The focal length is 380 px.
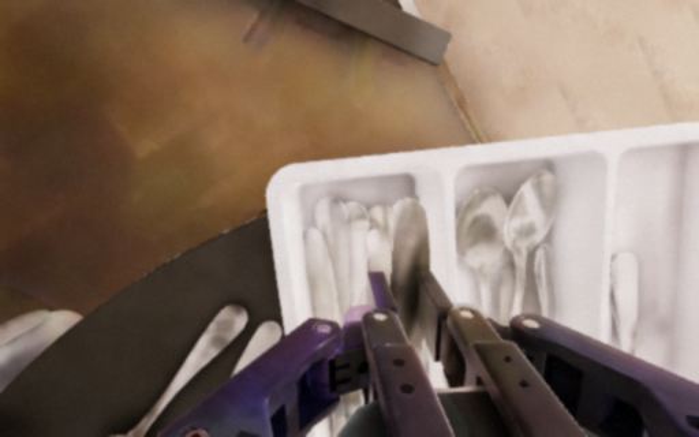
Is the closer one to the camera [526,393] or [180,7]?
[526,393]

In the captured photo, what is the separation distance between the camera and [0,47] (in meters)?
0.88

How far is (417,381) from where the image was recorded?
0.09m

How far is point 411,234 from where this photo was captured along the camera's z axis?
15.3cm

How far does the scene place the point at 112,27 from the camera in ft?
2.89

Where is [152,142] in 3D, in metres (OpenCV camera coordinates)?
(-0.489, -0.188, 0.934)

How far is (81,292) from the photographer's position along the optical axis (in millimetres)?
994

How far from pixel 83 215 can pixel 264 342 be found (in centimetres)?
93.4

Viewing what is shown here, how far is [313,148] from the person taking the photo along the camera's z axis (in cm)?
95.8

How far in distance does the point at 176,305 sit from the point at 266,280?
64mm

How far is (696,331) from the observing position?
10.33 inches

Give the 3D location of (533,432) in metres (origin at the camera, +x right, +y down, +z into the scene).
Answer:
(0.035, 0.041, 0.072)

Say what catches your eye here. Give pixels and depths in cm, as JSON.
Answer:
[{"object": "knife", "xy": [324, 294], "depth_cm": 24.9}, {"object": "spoon", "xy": [486, 232], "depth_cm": 25.3}]

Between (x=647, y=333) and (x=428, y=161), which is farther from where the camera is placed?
(x=647, y=333)

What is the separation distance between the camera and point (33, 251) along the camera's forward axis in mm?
968

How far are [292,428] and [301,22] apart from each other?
96.3 centimetres

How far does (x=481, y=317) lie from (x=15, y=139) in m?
1.19

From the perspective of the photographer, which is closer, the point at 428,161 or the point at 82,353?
the point at 428,161
